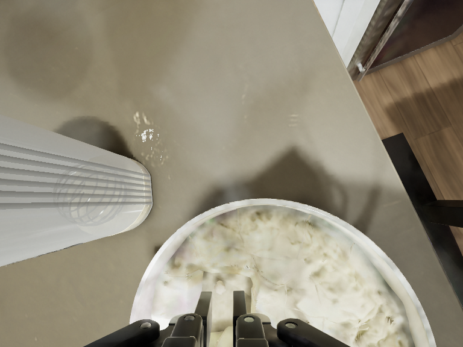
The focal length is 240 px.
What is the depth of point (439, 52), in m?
1.042
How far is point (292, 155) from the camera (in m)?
0.205
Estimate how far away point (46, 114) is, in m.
0.263
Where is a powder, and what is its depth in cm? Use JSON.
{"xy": [310, 305], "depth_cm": 14.0}
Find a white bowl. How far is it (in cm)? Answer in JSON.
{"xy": [407, 296], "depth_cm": 12.1}
